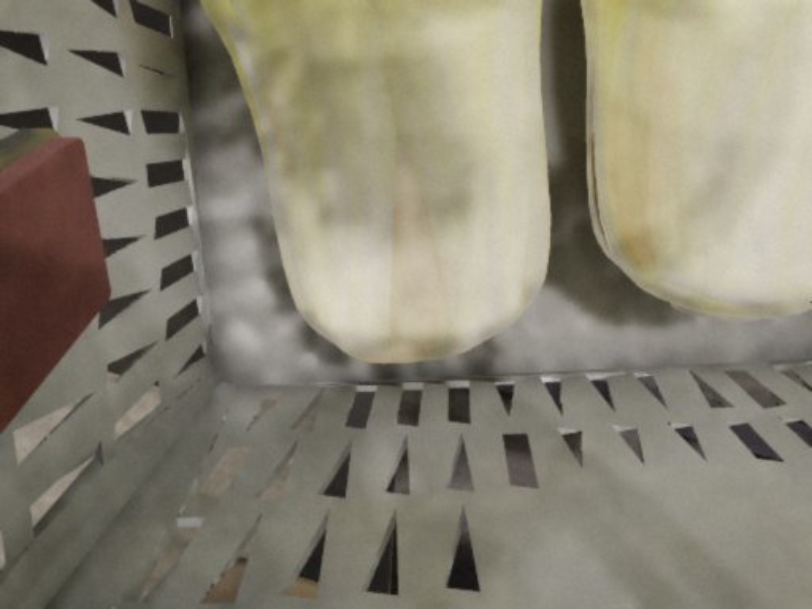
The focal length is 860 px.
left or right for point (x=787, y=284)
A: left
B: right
B
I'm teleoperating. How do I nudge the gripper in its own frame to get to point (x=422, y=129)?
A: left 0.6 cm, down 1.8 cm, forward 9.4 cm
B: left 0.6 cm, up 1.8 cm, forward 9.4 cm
A
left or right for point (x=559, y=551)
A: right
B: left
A
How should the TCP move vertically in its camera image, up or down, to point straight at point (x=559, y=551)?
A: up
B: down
B
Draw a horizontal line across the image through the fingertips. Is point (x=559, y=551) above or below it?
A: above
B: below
B
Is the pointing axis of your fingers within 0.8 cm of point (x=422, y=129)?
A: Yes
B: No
B
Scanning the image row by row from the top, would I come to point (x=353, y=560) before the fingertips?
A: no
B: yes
A
